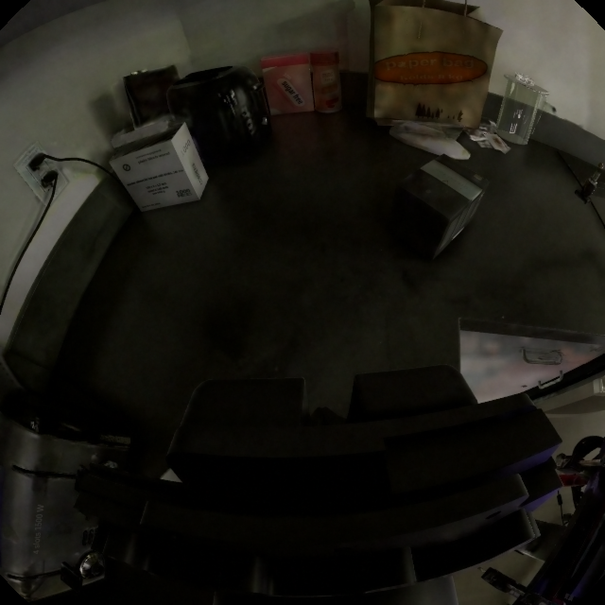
When you look at this photo, can you tell me which of the two, the clear plastic container at (x=510, y=118) or the white box at (x=169, y=148), is positioned farther away from the camera that took it?
Answer:
The clear plastic container
The point at (x=170, y=50) is how far from the camera?
Answer:
18.3 in
Say which is more distant from the camera: the pink package at (x=285, y=74) or the point at (x=52, y=152).
Answer:
The pink package at (x=285, y=74)
Any idea how far the clear plastic container at (x=510, y=118) is from the black appliance at (x=200, y=97)?
Answer:
28.3 in
Is the camera closer to the canister at (x=327, y=68) than to the point at (x=447, y=209)?
Answer:
No
Is it the point at (x=489, y=420) or the black appliance at (x=200, y=97) that's farther from the camera?
Answer:
The black appliance at (x=200, y=97)
